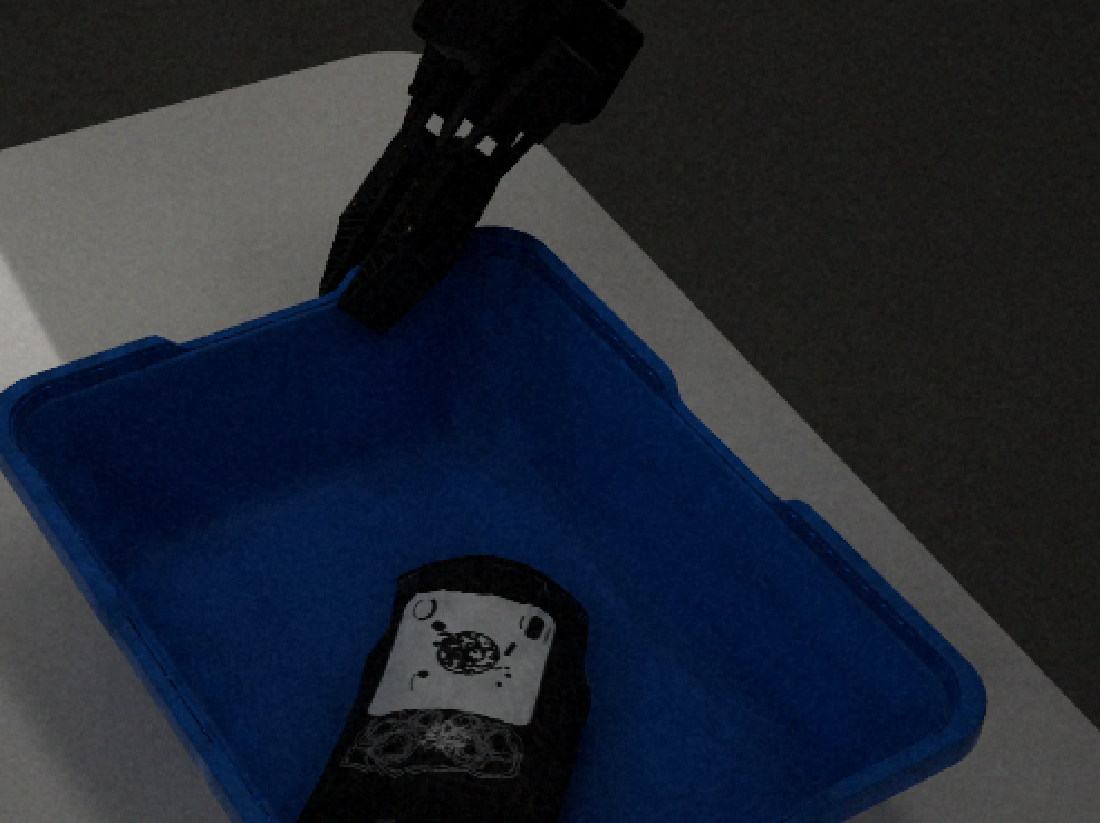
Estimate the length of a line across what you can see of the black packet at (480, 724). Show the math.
Physical size ≈ 8.2 cm
Edge pixels: (359, 688), (577, 753)
Apparent size = √((577 − 359)² + (753 − 688)²) = 227 px
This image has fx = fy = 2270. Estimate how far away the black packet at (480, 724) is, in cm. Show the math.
Distance from the camera = focal length × physical size / apparent size = 2270 × 8.2 / 227 = 82.0 cm
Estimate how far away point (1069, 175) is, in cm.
242.8
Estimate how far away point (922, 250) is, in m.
2.311
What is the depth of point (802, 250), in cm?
230.1
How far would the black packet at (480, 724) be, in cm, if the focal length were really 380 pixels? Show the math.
Distance from the camera = focal length × physical size / apparent size = 380 × 8.2 / 227 = 13.7 cm
